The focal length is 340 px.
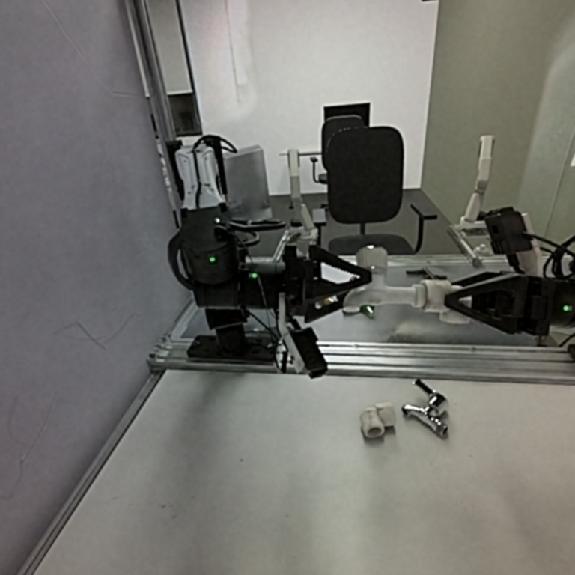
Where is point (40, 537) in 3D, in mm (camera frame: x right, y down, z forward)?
(-353, 356, 487)

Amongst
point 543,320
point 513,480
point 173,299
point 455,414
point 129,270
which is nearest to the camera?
point 543,320

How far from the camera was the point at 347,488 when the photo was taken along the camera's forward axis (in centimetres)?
50.3

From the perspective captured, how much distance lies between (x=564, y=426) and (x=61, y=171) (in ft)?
2.988

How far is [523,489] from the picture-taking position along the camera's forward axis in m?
0.482

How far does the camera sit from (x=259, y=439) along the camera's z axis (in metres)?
0.589

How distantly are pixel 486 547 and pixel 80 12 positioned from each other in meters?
0.997

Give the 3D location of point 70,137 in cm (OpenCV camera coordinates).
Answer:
(-35.2, -24.4, 55.6)

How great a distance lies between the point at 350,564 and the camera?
1.379 ft

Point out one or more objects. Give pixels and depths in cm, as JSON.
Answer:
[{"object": "silver chrome water faucet", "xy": [428, 414], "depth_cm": 58.3}, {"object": "white plastic pipe fitting", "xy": [372, 417], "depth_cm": 57.0}, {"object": "white plastic water faucet", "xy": [379, 262], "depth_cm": 41.4}]

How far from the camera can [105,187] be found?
2.098 feet

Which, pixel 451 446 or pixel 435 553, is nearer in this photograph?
pixel 435 553

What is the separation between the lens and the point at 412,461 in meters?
0.532

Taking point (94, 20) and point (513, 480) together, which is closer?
point (513, 480)

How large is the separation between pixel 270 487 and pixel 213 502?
0.085 meters

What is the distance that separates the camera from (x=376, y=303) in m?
0.408

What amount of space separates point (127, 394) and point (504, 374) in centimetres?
74.6

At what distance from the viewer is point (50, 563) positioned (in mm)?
448
